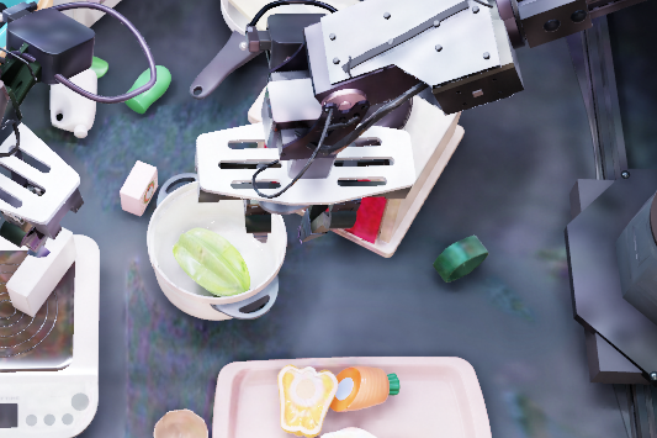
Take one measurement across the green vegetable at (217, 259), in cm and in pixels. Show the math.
Real size ≈ 4.6 cm
Edges: (196, 281), (232, 244)
Size in pixels = √((232 − 196)² + (281 − 244)²) = 52 px
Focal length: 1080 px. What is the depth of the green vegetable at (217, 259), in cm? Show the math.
Depth = focal length × real size / size in pixels = 1080 × 4.6 / 52 = 95.5 cm
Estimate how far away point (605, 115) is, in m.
1.003
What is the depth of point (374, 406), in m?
0.900
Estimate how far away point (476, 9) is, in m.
0.582
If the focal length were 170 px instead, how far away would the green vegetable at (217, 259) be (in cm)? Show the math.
Depth = focal length × real size / size in pixels = 170 × 4.6 / 52 = 15.0 cm
